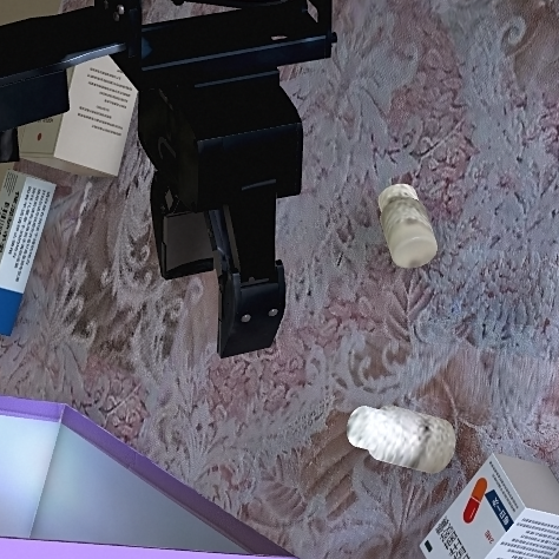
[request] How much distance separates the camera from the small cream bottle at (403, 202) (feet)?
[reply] About 5.0 ft
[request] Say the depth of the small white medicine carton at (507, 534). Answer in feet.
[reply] About 4.5 ft
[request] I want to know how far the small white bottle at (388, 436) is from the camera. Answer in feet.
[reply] About 4.7 ft
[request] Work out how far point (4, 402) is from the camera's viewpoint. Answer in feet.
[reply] About 5.8 ft
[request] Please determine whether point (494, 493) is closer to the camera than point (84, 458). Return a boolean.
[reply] True
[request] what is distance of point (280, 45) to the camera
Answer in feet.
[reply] About 4.2 ft
